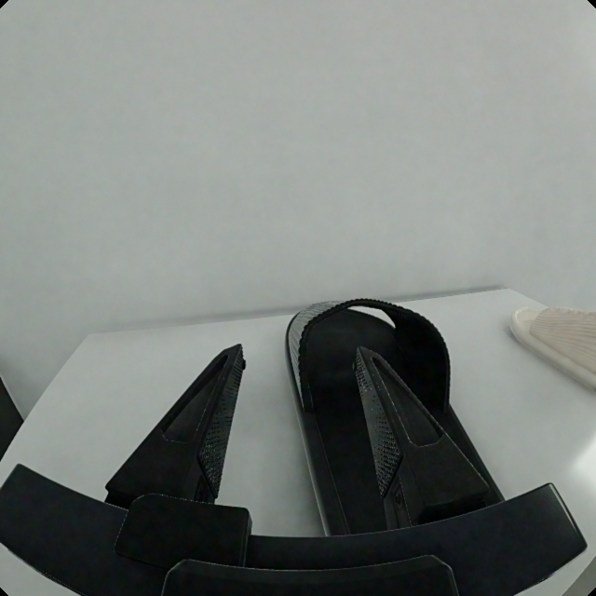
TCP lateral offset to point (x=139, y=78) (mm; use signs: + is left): +152
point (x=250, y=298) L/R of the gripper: left
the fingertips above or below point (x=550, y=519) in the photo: above
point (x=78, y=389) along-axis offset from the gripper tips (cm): 4.3
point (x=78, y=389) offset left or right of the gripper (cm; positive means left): +17.6
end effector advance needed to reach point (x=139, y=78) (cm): 16.2
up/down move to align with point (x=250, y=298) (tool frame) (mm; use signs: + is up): -50
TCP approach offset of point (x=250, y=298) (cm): 18.0
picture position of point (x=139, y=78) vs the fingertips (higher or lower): higher
